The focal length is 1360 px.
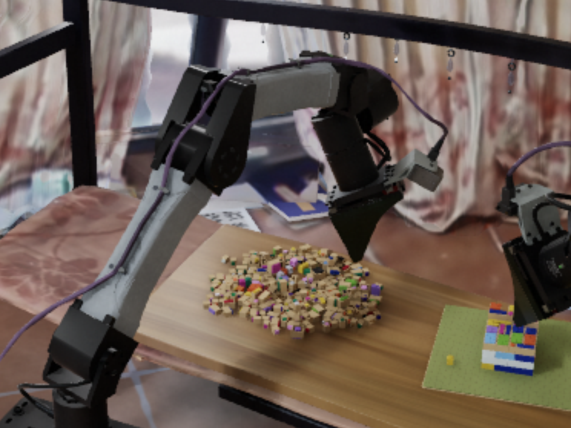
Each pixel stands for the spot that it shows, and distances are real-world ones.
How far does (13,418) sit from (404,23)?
0.712m

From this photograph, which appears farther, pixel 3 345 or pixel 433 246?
pixel 433 246

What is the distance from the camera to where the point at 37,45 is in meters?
2.013

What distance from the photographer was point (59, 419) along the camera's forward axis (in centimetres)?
154.4

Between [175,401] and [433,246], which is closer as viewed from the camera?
[175,401]

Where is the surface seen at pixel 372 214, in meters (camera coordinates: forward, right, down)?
(1.795, 0.114, 0.000)

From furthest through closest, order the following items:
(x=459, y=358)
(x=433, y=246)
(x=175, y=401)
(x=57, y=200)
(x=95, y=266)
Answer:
(x=433, y=246)
(x=175, y=401)
(x=57, y=200)
(x=95, y=266)
(x=459, y=358)

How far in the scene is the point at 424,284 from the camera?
1915 mm

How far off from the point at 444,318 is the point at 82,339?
54.2 cm

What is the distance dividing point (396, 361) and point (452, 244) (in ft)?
4.090

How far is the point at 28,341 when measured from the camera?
2603mm

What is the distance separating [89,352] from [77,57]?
72.0 centimetres

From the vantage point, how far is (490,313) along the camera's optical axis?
1757 mm

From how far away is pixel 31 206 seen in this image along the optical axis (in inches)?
117.93

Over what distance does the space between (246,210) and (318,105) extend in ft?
4.515

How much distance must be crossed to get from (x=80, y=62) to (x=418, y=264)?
1.053 metres

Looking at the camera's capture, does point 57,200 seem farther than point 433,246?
No

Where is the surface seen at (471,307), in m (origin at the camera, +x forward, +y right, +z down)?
(1.864, 0.253, 0.127)

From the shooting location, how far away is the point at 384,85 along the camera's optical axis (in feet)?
5.950

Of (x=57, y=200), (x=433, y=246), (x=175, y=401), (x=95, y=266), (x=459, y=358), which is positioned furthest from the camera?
(x=433, y=246)

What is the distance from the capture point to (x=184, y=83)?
1581 millimetres

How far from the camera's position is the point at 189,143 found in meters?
1.557

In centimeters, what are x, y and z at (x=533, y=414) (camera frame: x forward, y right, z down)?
(165.6, 29.7, 24.2)
